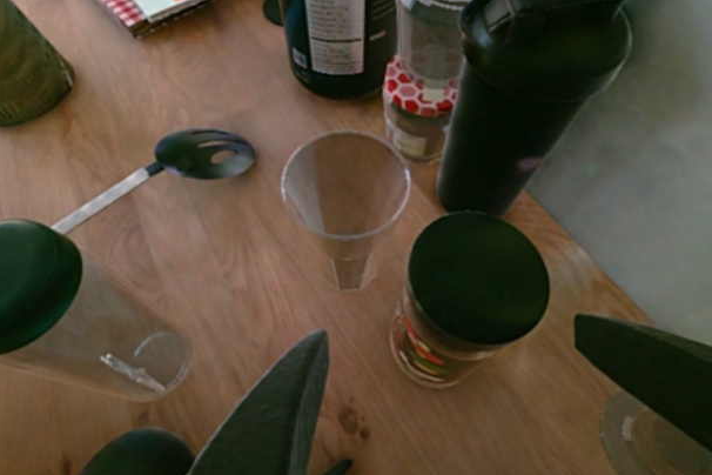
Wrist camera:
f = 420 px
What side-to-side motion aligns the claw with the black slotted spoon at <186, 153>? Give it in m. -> left 0.18
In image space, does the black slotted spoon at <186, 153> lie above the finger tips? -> yes
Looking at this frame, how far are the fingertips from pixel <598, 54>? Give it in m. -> 0.18
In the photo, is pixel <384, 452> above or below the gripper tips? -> below
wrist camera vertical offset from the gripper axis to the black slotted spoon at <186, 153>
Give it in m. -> up 0.07
